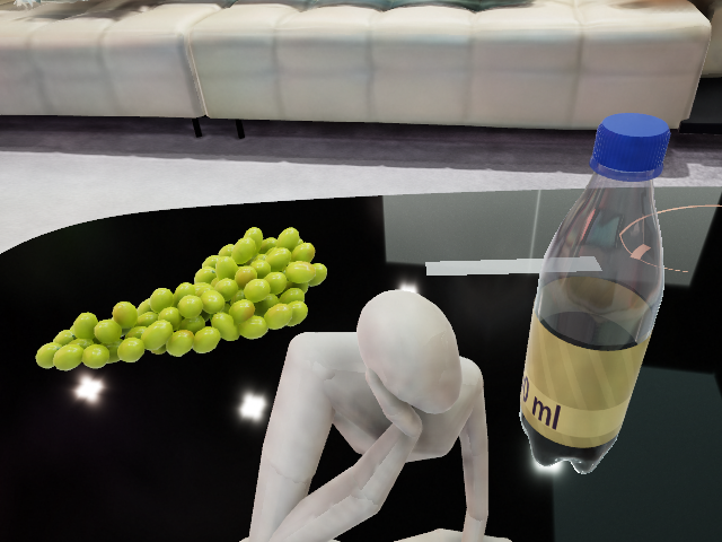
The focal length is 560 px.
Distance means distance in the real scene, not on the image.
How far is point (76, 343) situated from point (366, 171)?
117.4 centimetres

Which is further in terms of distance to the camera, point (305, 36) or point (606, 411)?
point (305, 36)

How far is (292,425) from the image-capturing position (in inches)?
9.03

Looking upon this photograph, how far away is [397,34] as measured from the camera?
4.904 feet

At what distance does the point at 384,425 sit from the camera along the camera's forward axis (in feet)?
0.76

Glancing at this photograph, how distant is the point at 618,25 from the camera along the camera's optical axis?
1.38 metres

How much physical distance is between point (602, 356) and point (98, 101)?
1908 mm

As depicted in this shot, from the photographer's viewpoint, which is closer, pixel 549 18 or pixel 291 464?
pixel 291 464

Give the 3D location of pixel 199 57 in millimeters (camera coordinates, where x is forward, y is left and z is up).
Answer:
(1655, 479, 632)

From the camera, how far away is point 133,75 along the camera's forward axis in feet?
5.70

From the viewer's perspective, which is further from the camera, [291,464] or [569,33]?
[569,33]

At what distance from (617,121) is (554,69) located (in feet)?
4.39

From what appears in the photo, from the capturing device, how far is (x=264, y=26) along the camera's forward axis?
5.211 ft

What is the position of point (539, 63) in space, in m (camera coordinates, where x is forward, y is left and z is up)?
(1.453, -0.464, 0.537)

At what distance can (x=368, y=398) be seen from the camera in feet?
0.76

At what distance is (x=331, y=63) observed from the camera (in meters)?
1.57

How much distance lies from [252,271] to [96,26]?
160.7 centimetres
